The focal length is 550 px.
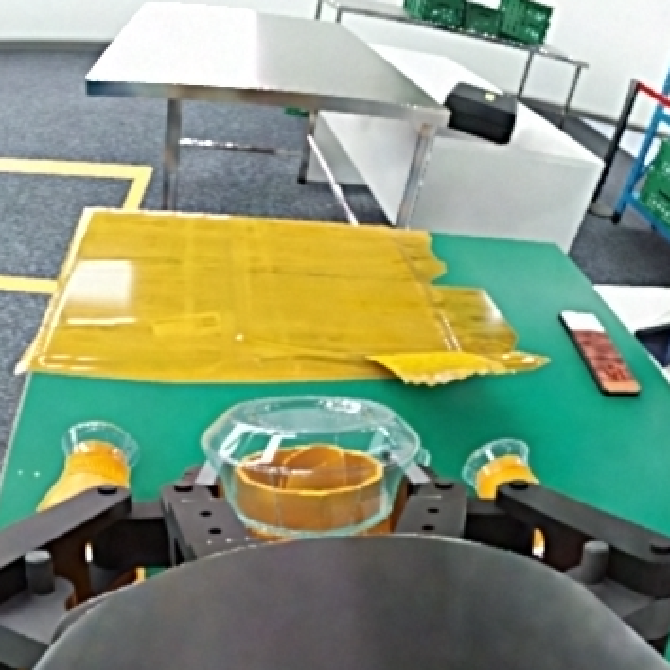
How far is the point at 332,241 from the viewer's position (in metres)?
0.776

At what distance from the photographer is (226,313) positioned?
60.9 cm

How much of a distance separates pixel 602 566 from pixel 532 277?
79.0 cm

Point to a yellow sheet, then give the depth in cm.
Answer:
[165, 271], 64.3 cm

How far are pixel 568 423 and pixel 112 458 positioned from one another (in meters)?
0.477

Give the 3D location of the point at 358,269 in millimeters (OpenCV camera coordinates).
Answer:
(32, -88, 732)

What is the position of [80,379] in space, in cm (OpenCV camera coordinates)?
(-24.6, 4.9, 49.2)

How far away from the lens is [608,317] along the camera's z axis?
778mm

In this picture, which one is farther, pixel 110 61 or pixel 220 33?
pixel 220 33

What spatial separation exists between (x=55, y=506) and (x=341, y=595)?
0.319ft

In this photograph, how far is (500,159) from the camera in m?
1.366

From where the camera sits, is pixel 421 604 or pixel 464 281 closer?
pixel 421 604

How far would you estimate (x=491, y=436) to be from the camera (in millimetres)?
551

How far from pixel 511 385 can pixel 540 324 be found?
15.1cm

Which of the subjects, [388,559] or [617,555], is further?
[617,555]

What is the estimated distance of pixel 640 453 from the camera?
56.5cm

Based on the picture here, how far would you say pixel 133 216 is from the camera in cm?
72.3

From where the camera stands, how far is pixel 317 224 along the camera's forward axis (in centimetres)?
80.5
